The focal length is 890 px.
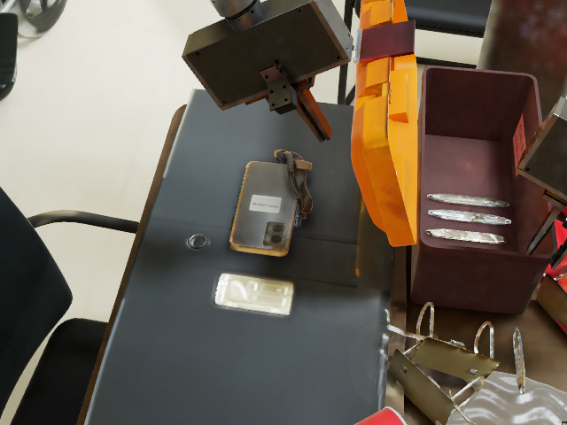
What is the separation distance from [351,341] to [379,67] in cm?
33.4

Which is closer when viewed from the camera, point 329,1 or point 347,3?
point 329,1

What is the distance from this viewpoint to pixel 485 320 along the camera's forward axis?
1156 mm

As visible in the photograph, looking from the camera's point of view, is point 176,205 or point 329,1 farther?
point 176,205

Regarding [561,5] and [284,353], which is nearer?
[284,353]

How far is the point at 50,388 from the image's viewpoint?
1430mm

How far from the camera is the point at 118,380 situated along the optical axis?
102.9cm

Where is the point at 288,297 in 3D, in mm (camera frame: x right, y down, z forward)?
(6, 108, 1122)

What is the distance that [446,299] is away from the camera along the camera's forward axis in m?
1.152

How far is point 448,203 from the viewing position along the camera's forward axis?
4.254 feet

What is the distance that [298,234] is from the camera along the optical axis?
1.203m

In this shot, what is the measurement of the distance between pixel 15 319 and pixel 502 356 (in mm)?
753

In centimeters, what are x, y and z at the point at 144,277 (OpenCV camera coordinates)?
(-17.7, 8.3, 113.5)

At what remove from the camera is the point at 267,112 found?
137.6 centimetres

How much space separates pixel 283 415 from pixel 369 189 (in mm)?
278

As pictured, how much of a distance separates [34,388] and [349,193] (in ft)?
1.996

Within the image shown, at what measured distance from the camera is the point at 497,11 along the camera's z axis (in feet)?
4.430
